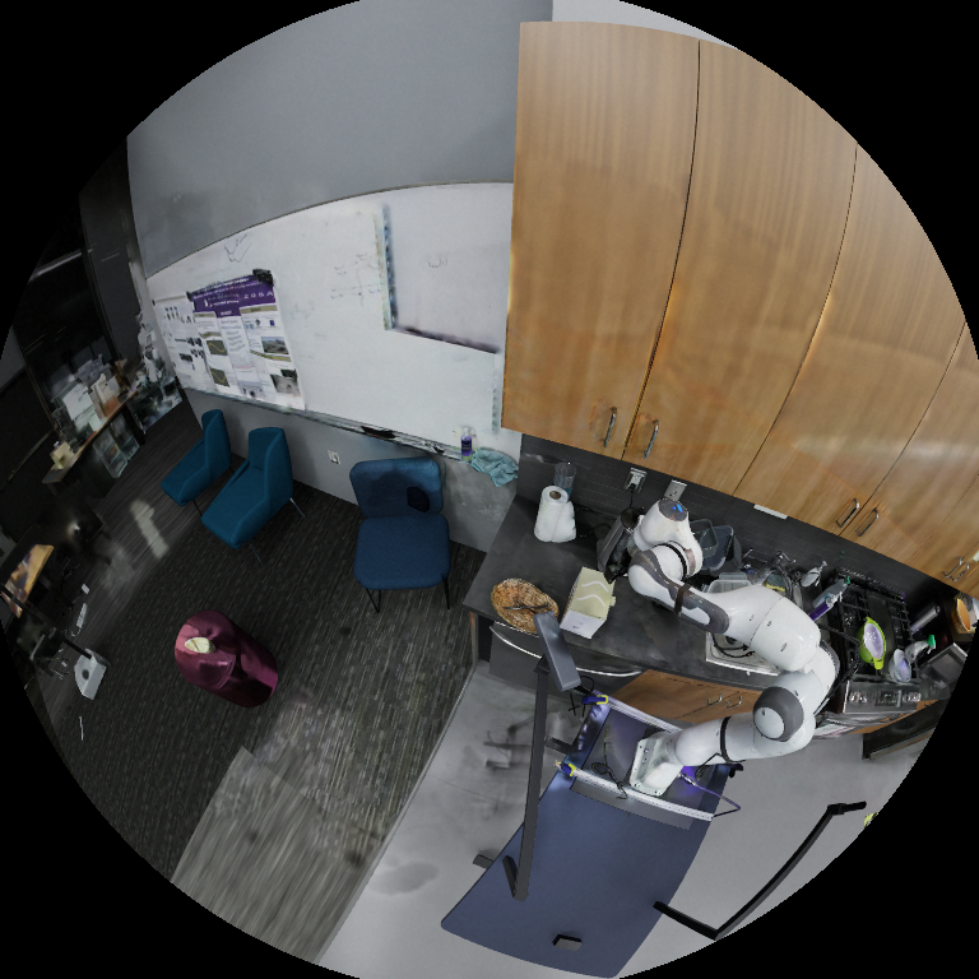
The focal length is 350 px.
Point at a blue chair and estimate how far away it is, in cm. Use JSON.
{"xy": [397, 510], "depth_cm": 188.5}
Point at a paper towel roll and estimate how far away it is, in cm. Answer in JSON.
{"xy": [555, 528], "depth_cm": 126.6}
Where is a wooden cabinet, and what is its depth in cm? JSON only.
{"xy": [578, 105], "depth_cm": 34.9}
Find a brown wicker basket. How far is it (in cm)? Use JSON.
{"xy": [534, 594], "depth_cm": 112.4}
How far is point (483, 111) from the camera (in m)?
0.65
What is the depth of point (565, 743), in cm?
138.2
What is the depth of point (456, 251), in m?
1.05
